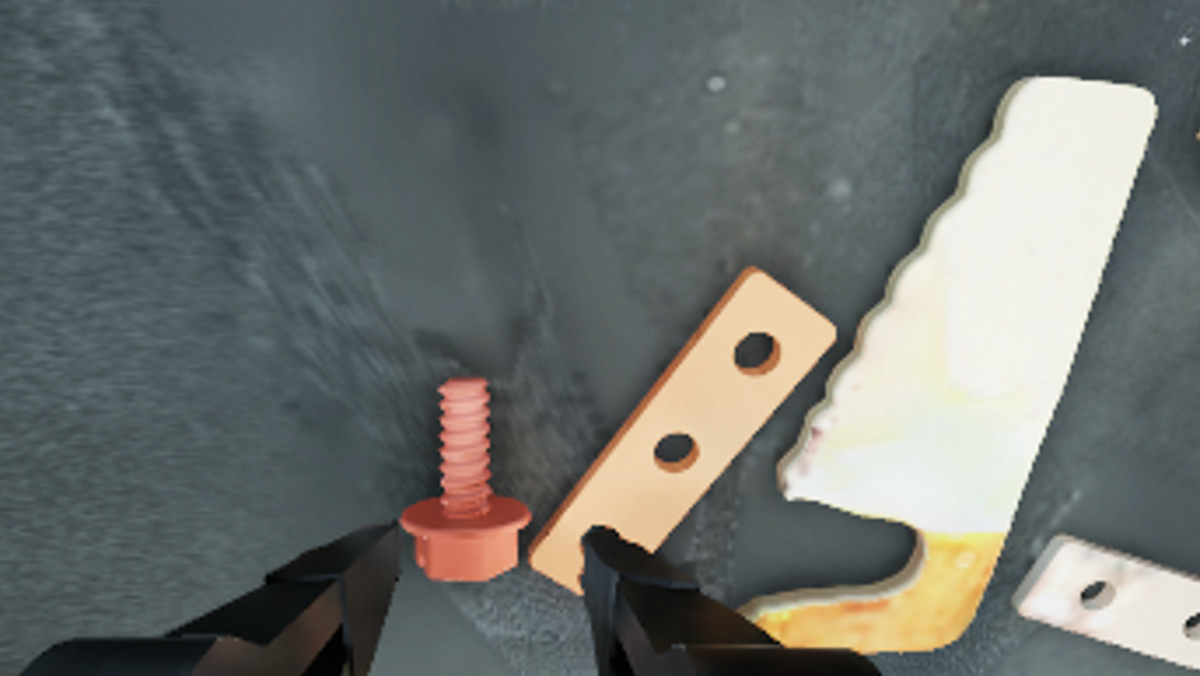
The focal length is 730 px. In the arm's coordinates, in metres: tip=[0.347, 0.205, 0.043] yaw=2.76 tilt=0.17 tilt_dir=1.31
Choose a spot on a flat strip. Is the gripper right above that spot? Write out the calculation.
Flat strip: at (711, 390)
Going straight down, the gripper lands at: (494, 419)
Gap right in the picture ≈ 0.059 m
Gap up in the picture ≈ 0.012 m
Picture right, in the arm's axes = (cos(yaw), sin(yaw)) = (cos(2.76), sin(2.76)) = (-0.928, 0.372)
Picture up, in the arm's axes = (-sin(yaw), cos(yaw)) = (-0.372, -0.928)
Move = gap right · picture right + gap up · picture up = 0.059 · (-0.928, 0.372) + 0.012 · (-0.372, -0.928) = (-0.059, 0.011) m
New position = tip + move = (0.347, 0.205) + (-0.059, 0.011) = (0.288, 0.216) m
Distance to move = √((-0.059)² + 0.011²) = 0.060 m
Lined up (within 0.02 m)? 0.060 ≥ 0.02, so no
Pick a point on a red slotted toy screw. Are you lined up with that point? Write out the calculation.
Red slotted toy screw: at (453, 523)
Going straight down, the gripper lands at: (494, 419)
Gap right in the picture ≈ -0.011 m
Gap up in the picture ≈ -0.015 m
Picture right, in the arm's axes = (cos(yaw), sin(yaw)) = (cos(2.76), sin(2.76)) = (-0.928, 0.372)
Picture up, in the arm's axes = (-sin(yaw), cos(yaw)) = (-0.372, -0.928)
Move = gap right · picture right + gap up · picture up = -0.011 · (-0.928, 0.372) + (-0.015) · (-0.372, -0.928) = (0.016, 0.010) m
New position = tip + move = (0.347, 0.205) + (0.016, 0.010) = (0.363, 0.215) m
Distance to move = √(0.016² + 0.010²) = 0.019 m
Lined up (within 0.02 m)? 0.019 < 0.02, so yes
